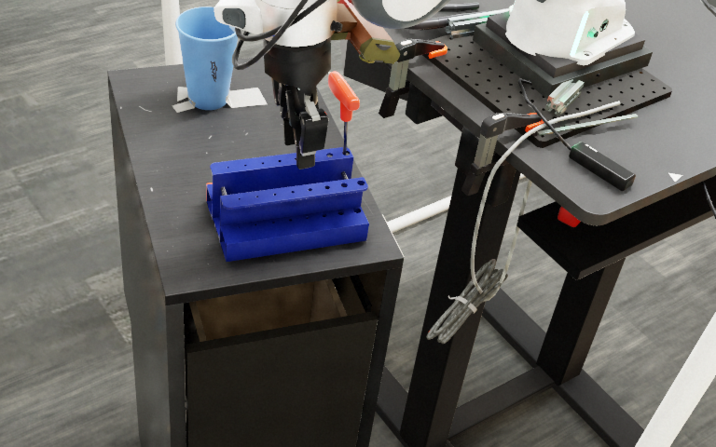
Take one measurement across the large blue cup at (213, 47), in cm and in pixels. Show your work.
True size ≈ 14.9 cm
Opposite edges: (210, 6), (219, 107)
Size in pixels = √((219 − 210)² + (107 − 6)²) = 101 px
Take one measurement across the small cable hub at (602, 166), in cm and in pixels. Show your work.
True size ≈ 10.4 cm
Opposite edges: (571, 147), (631, 184)
Size in pixels = √((631 − 571)² + (184 − 147)²) = 70 px
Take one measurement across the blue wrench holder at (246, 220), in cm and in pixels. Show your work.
True size ≈ 20.8 cm
Opposite edges: (210, 213), (366, 190)
Size in pixels = √((366 − 210)² + (213 − 190)²) = 158 px
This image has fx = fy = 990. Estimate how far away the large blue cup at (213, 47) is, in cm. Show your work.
Depth = focal length × true size / size in pixels = 990 × 14.9 / 101 = 146.0 cm
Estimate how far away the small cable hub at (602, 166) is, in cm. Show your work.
Depth = focal length × true size / size in pixels = 990 × 10.4 / 70 = 147.1 cm
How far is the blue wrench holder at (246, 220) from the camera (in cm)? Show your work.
Depth = focal length × true size / size in pixels = 990 × 20.8 / 158 = 130.3 cm
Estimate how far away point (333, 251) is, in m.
1.29
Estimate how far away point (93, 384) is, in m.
2.27
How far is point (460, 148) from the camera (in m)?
1.58
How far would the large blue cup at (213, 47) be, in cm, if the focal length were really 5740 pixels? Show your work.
Depth = focal length × true size / size in pixels = 5740 × 14.9 / 101 = 846.8 cm
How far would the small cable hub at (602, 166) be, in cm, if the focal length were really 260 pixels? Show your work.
Depth = focal length × true size / size in pixels = 260 × 10.4 / 70 = 38.6 cm
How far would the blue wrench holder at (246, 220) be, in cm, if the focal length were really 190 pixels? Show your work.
Depth = focal length × true size / size in pixels = 190 × 20.8 / 158 = 25.0 cm
